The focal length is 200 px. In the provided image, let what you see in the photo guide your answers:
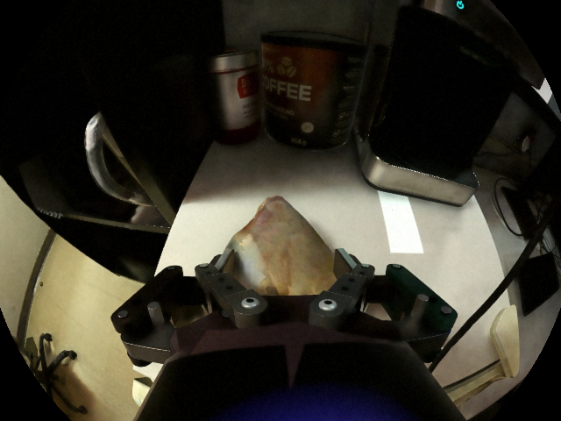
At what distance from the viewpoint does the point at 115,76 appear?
105 mm

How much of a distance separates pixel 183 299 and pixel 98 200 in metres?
0.53

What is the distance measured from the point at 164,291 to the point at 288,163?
0.23 meters

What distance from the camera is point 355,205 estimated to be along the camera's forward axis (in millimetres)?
239

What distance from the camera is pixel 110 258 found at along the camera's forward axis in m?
0.92

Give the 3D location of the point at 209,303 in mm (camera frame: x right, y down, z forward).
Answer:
(-33, 44, 86)

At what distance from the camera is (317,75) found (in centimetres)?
20.2

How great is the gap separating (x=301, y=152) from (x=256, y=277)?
215 mm

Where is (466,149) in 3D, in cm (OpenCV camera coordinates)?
(30.3, -9.9, 22.4)

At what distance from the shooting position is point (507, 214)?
39.5 cm

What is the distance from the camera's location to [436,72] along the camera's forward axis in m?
0.21

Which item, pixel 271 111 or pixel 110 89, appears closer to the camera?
pixel 110 89

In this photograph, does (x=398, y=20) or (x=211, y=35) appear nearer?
(x=398, y=20)

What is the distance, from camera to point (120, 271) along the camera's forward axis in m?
0.93

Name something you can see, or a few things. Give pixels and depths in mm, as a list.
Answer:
- large coffee can [311, 78]: 206 mm
- silver can [241, 90]: 237 mm

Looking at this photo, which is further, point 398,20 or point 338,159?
point 338,159

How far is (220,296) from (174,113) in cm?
23.9

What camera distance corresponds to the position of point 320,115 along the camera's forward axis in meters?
0.25
